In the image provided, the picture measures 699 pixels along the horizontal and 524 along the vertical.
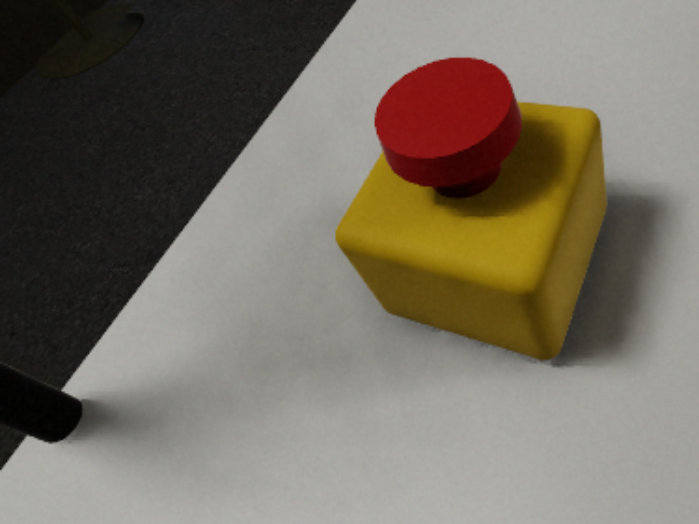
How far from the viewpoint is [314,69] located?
1.099 ft

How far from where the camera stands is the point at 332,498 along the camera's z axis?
0.200 metres

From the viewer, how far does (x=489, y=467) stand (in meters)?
0.184

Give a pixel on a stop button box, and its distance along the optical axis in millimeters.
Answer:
(442,198), 175 millimeters

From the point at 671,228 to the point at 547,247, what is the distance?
0.077m

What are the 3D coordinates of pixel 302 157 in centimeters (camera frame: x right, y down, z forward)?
(-2.3, -5.3, 29.6)

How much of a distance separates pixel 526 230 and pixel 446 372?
0.069 m

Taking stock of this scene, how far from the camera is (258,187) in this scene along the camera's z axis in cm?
29.6

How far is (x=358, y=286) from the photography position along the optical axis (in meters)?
0.240

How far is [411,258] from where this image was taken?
0.171 metres

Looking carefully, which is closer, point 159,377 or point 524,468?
point 524,468

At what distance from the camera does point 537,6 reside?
0.960 feet

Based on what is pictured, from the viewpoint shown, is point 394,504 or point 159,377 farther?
point 159,377

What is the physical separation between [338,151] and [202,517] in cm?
16.2

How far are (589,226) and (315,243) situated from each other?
0.120 m

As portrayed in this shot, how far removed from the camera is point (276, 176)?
296mm

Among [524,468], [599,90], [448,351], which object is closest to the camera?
[524,468]

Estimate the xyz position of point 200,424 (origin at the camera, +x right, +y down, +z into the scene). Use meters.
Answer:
(-0.053, 0.059, 0.235)
